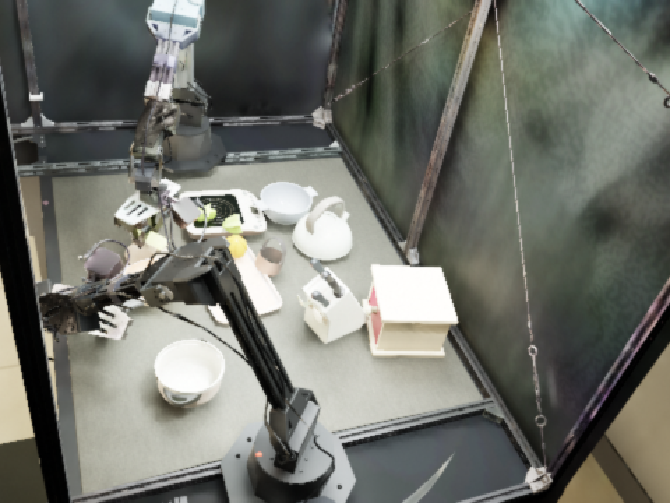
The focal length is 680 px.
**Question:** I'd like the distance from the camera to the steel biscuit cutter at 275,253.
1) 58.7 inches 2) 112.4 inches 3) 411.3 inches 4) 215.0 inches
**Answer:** 1) 58.7 inches

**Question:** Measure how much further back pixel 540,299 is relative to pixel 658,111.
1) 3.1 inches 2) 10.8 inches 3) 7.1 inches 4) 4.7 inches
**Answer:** 2) 10.8 inches

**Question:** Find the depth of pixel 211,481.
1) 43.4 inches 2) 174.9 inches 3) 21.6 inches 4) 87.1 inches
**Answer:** 1) 43.4 inches

